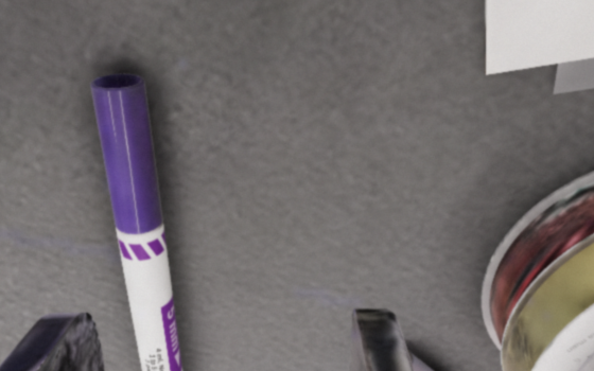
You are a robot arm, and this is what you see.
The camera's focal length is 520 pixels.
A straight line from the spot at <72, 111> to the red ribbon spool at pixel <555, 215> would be 147 mm long.
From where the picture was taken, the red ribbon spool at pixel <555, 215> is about 156 mm away.
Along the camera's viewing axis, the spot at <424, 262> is 176 mm out.
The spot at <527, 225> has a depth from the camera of 165 mm.
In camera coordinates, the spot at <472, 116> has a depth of 151 mm.
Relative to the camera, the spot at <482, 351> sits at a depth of 194 mm.
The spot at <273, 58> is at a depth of 146 mm.
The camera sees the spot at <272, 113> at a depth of 154 mm.
